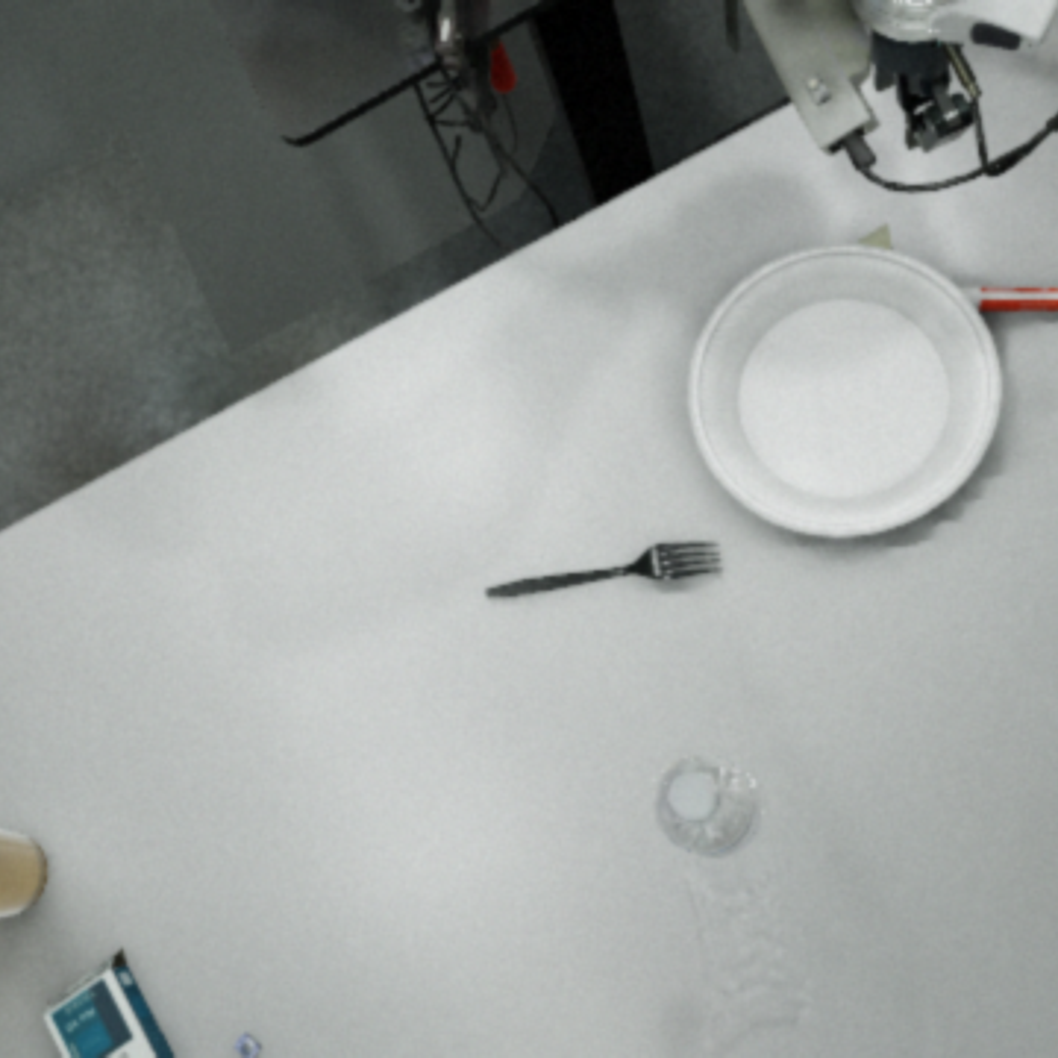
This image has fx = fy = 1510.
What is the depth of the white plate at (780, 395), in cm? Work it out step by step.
Physical size ≈ 22.6 cm
Edges: (687, 390), (1002, 390)
Apparent size = 1002 - 687 = 315 px
Depth = focal length × physical size / apparent size = 1510 × 22.6 / 315 = 108.3 cm
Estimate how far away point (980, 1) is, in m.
0.91
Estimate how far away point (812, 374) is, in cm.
114.6
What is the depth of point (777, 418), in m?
1.14
